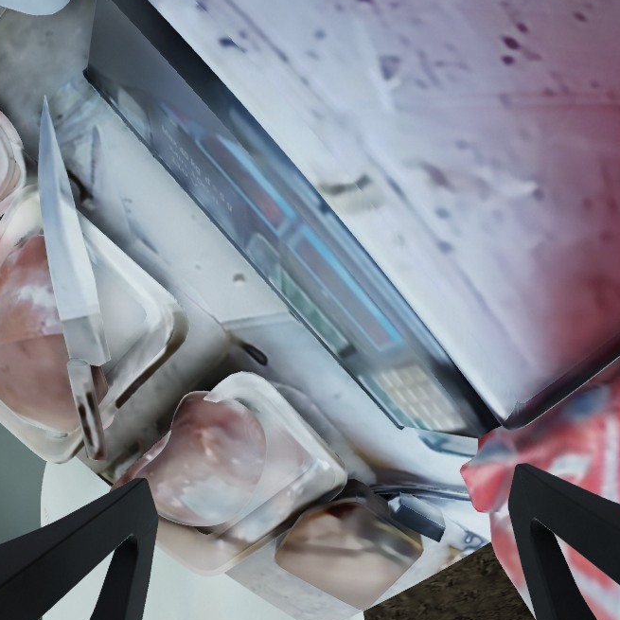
**Question:** What's the distance between point x=464, y=323 and point x=595, y=3, in cm? A rough figure will do.
**Answer:** Roughly 16cm.

**Question:** Estimate the camera's range to the weighing scale near x=550, y=8. (in cm) A rough figure will do.
**Answer:** I'd say 16cm.

**Question:** depth of the brownish block near x=341, y=558 relative to point x=595, y=3, how much more
(in cm) A rough figure will do.
**Answer:** 22cm, approximately.

**Question:** How far away from the viewer does the knife near x=75, y=327 sit, in cm? A rough figure will do.
**Answer:** Estimated at 31cm.

**Question:** camera to point x=616, y=120 distance pls
(in cm) A rough figure will do.
**Answer:** The depth is 18cm.

**Question:** What's the depth to point x=459, y=283, in cm? A rough figure will do.
**Answer:** It's roughly 21cm from the lens.

**Question:** From the camera, how far is point x=540, y=192, in cm? A rough figure will do.
**Answer:** Roughly 19cm.

